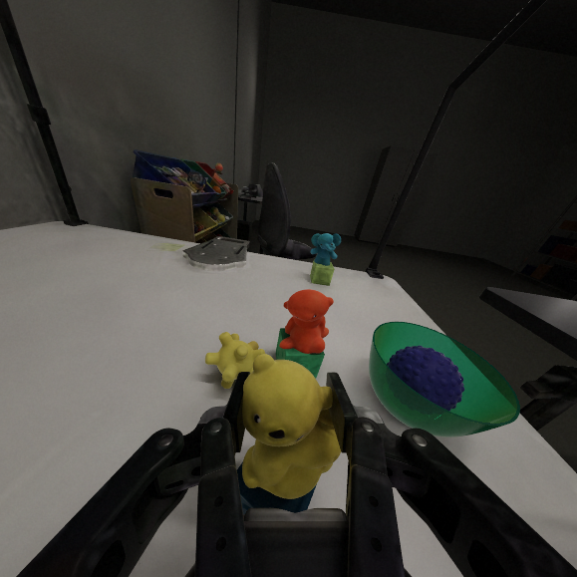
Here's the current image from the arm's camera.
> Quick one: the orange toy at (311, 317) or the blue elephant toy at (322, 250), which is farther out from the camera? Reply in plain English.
Between the blue elephant toy at (322, 250) and the orange toy at (311, 317), the one lying at greater depth is the blue elephant toy.
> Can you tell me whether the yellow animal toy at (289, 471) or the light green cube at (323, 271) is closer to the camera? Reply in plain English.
Looking at the yellow animal toy at (289, 471) and the light green cube at (323, 271), the camera sits closer to the yellow animal toy.
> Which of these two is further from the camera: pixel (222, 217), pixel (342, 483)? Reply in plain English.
Out of pixel (222, 217) and pixel (342, 483), the one further from the camera is pixel (222, 217).
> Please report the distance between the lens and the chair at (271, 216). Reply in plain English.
Measured from the camera, the chair at (271, 216) is 155.4 cm away.
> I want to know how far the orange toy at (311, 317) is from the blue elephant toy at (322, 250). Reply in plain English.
Going straight from the orange toy at (311, 317) to the blue elephant toy at (322, 250) covers 35.2 cm.
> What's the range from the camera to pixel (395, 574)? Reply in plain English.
From where the picture was taken, pixel (395, 574) is about 4.1 cm away.
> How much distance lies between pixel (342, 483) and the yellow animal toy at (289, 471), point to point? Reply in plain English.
Measured in 3D, the distance from pixel (342, 483) to the yellow animal toy at (289, 471) is 12.3 cm.
